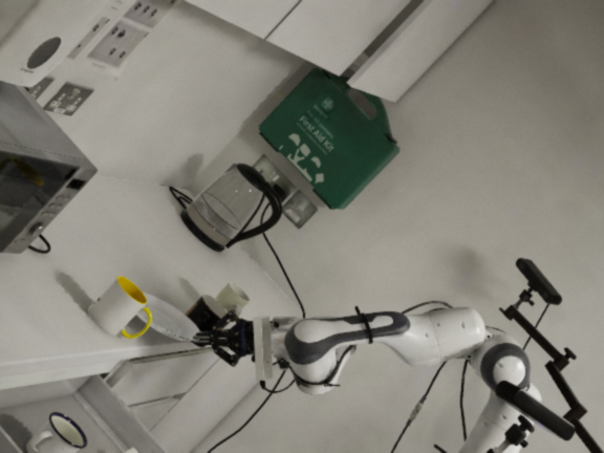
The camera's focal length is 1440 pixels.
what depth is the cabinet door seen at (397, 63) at Somewhere near 382 cm.
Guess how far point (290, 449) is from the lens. Maybe 427 cm.
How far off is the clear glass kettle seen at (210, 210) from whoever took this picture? Its depth is about 404 cm.
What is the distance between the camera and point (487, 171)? The depth is 413 cm.
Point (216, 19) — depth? Point (216, 19) sits about 357 cm away.
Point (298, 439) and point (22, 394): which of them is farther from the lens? Point (298, 439) sits farther back.
